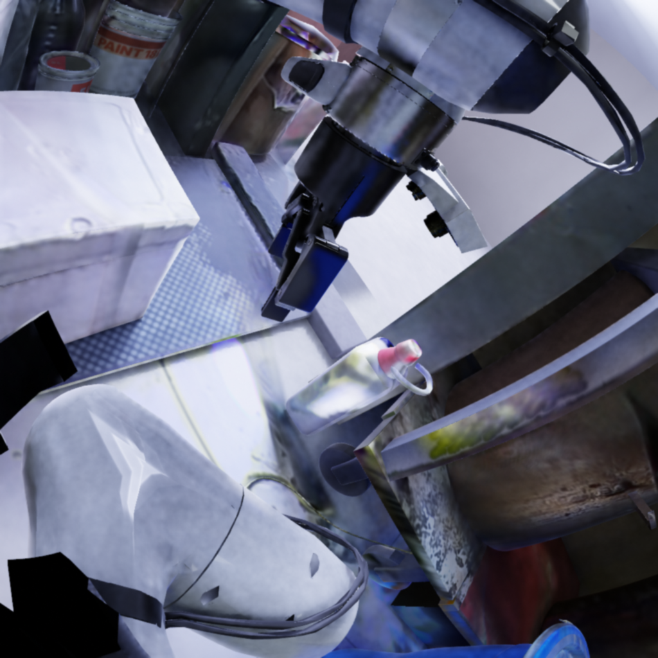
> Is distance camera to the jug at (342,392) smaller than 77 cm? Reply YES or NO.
YES
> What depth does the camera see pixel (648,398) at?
30.4 cm
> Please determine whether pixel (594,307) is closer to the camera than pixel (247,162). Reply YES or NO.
YES
